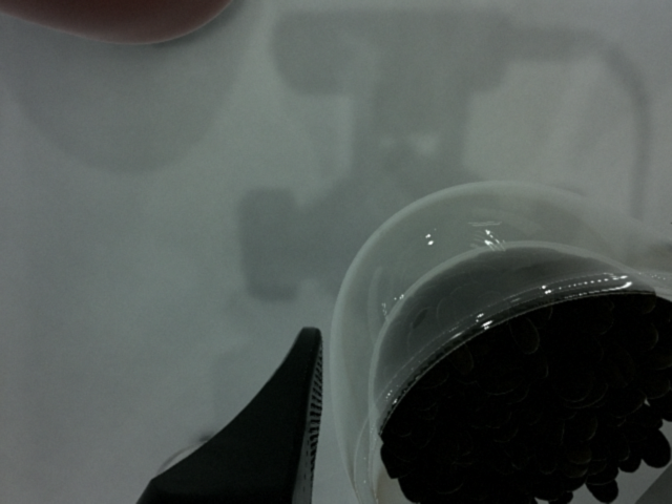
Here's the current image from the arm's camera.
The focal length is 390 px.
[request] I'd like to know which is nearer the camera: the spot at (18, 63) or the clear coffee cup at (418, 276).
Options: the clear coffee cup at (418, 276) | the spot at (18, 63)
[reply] the clear coffee cup at (418, 276)
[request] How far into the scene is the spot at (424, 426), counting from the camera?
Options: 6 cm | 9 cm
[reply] 9 cm
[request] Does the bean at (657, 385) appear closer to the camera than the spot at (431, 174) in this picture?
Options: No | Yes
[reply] Yes
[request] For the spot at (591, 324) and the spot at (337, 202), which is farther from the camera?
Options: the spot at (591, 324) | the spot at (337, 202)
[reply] the spot at (337, 202)
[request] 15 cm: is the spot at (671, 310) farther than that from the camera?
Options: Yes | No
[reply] No
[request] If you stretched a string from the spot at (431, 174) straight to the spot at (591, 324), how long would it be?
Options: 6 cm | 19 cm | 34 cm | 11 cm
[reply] 11 cm
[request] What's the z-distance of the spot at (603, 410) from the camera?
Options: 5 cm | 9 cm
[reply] 9 cm
